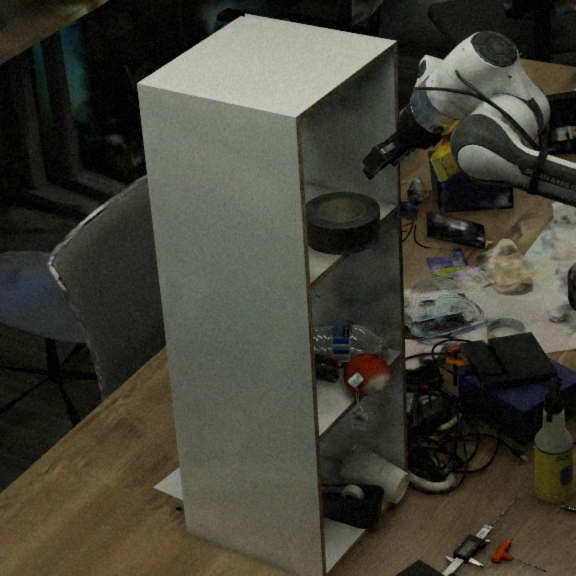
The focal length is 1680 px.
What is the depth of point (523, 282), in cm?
374.9
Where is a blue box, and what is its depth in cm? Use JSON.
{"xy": [520, 422], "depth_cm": 324.4}
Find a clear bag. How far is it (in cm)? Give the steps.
Position in the image: (436, 285)
Endpoints: (424, 282), (480, 290)
Size in pixels = √((480 − 424)² + (290 − 282)²) = 57 px
True size ≈ 13.1 cm
Distance from the camera = focal length × true size / size in pixels = 1680 × 13.1 / 57 = 386.1 cm
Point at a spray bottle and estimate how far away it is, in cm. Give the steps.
Position in the image: (546, 474)
Endpoints: (535, 456), (573, 456)
Size in pixels = 573 − 535 = 38 px
True size ≈ 6.7 cm
Distance from the camera = focal length × true size / size in pixels = 1680 × 6.7 / 38 = 296.2 cm
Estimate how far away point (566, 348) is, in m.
3.538
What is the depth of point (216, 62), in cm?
270.5
